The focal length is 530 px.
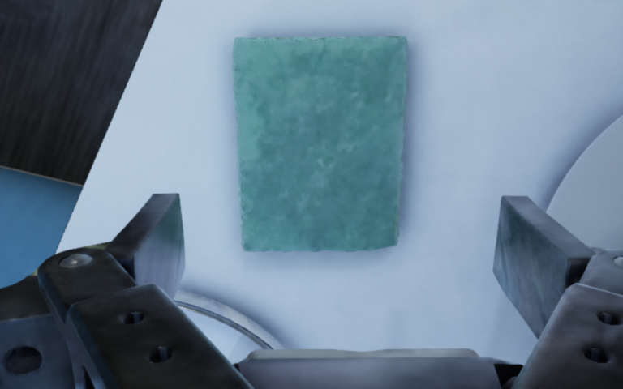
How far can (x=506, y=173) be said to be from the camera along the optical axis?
0.21 meters

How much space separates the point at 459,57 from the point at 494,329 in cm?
12.2

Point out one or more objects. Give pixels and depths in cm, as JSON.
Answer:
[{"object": "green sponge", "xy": [326, 184], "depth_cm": 19.6}]

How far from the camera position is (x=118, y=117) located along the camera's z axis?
0.21m

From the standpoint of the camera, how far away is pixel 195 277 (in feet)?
0.75

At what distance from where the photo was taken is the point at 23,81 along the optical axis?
815 millimetres

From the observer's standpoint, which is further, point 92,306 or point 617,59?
point 617,59

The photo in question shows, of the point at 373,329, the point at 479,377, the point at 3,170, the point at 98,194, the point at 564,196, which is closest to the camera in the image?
the point at 479,377

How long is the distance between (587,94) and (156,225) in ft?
0.57

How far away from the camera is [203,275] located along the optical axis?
22.8cm

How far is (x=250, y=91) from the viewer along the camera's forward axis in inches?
7.28

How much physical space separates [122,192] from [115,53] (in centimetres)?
66.0

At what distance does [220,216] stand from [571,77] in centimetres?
14.9

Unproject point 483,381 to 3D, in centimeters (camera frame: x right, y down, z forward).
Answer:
(2.0, 2.2, 6.2)

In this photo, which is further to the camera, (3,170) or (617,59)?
(3,170)

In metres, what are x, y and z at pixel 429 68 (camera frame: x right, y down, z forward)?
(0.045, -0.048, 0.201)

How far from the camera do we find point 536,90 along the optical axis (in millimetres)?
203

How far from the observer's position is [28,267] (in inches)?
16.97
